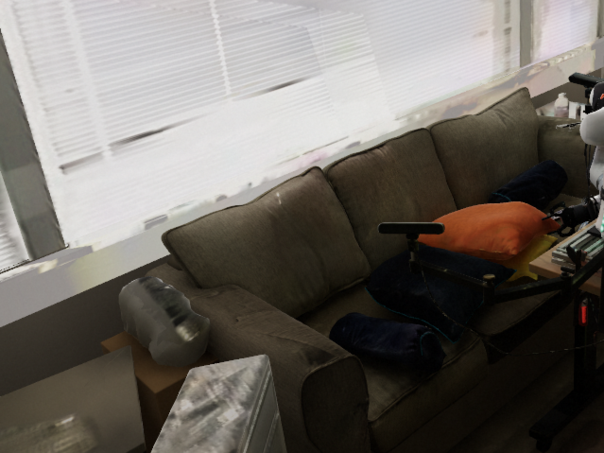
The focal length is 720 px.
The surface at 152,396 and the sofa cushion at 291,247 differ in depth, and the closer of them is the surface at 152,396.
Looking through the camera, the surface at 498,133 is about 3.27 m away.
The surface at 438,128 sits 3.17 m from the camera.
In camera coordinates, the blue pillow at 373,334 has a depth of 2.34 m.
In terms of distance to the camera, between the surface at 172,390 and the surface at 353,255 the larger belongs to the surface at 353,255.
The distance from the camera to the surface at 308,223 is 2.66 m.
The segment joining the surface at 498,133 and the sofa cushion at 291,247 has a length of 1.26 m.
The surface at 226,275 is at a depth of 2.45 m.
